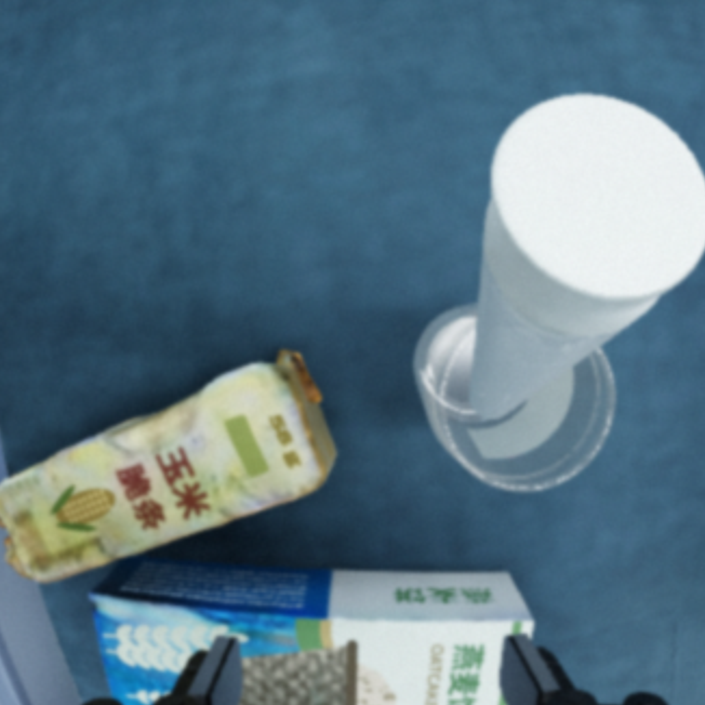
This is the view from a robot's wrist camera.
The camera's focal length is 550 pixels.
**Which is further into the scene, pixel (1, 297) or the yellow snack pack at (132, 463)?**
Pixel (1, 297).

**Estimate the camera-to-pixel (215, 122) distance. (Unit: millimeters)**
255 millimetres.

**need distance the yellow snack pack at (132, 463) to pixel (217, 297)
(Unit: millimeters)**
90 millimetres.

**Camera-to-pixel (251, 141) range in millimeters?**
254 millimetres.

